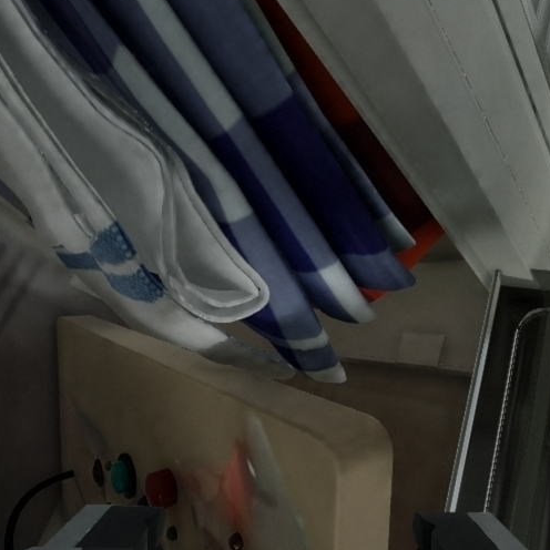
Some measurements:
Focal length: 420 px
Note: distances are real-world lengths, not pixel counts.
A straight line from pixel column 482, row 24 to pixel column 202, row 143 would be 75 millimeters long.
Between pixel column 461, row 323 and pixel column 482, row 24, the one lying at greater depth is pixel column 461, row 323.
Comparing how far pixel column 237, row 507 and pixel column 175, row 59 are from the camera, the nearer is pixel column 175, row 59.
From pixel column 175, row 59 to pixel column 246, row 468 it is 100 millimeters.
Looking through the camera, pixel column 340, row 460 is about 86 millimeters away.
